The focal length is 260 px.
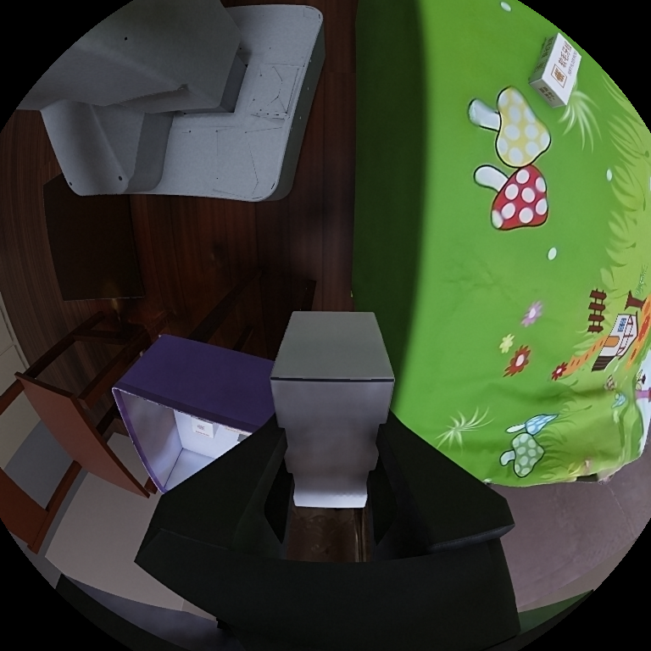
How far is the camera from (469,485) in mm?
41

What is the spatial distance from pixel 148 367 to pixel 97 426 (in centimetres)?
105.2

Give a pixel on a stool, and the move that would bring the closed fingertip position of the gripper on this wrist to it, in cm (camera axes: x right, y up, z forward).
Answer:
(219, 310), offset (-21.6, 6.3, 38.7)

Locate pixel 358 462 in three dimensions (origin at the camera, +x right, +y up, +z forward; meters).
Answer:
(0.012, -0.049, 0.083)

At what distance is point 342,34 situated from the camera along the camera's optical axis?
418mm

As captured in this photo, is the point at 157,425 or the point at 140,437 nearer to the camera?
the point at 140,437

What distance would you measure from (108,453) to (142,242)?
2.317 ft

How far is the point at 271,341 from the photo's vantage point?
0.91 meters

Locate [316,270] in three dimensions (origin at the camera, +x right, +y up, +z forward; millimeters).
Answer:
(-27, 167, 786)

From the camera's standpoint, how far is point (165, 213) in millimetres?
693

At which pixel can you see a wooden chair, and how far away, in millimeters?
(53,415), 461 millimeters

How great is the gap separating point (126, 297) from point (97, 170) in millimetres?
650

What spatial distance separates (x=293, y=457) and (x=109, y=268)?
1.10 metres

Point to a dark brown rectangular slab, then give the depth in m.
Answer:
(81, 229), 0.668 m

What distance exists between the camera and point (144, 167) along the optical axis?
36.2cm

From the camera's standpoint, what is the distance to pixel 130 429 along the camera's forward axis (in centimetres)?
26.8

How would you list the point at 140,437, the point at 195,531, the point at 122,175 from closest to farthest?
the point at 195,531, the point at 140,437, the point at 122,175

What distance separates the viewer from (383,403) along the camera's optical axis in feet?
0.23

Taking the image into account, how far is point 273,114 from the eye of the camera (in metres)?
0.38

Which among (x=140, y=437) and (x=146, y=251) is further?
(x=146, y=251)
